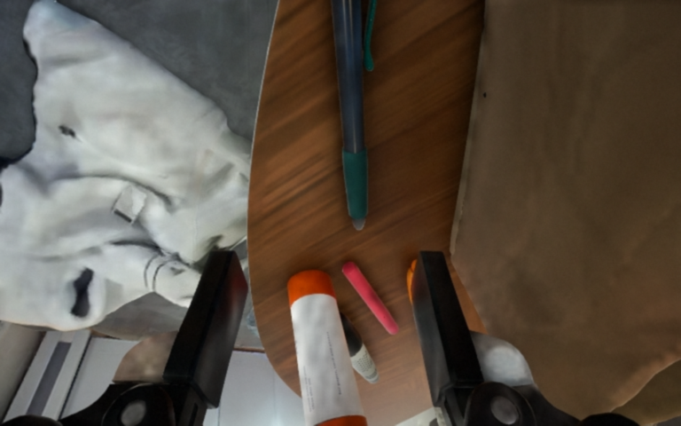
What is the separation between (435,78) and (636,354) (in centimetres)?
10.5

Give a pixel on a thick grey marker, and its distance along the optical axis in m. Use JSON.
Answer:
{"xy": [365, 360], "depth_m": 0.259}

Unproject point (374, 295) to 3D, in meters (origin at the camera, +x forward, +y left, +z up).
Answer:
(0.211, -0.023, -0.054)

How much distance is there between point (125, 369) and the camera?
0.072 metres

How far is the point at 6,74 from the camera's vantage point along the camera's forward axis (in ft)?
1.625

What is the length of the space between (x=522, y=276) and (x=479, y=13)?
9.5 centimetres

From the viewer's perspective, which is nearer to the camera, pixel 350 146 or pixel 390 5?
pixel 390 5

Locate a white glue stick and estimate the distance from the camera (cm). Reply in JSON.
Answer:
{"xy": [330, 390], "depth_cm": 14.3}

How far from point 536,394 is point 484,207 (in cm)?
8.4

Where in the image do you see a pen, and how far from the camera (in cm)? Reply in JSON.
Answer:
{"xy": [352, 87], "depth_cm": 11.2}

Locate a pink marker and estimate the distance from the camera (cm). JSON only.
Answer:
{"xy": [378, 306], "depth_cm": 21.8}

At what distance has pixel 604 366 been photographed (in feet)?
0.277

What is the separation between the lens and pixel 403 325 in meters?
0.264

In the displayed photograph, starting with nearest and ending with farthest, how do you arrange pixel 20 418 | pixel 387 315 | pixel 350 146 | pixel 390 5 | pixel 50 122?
pixel 20 418, pixel 390 5, pixel 350 146, pixel 387 315, pixel 50 122

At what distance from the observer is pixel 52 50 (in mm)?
457

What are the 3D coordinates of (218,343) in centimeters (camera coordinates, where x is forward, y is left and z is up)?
(8.3, 3.2, -3.4)

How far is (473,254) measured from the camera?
0.162m

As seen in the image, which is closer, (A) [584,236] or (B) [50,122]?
(A) [584,236]

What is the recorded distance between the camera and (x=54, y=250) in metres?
0.628

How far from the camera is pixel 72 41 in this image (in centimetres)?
46.0

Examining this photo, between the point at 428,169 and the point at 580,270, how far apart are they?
0.275ft
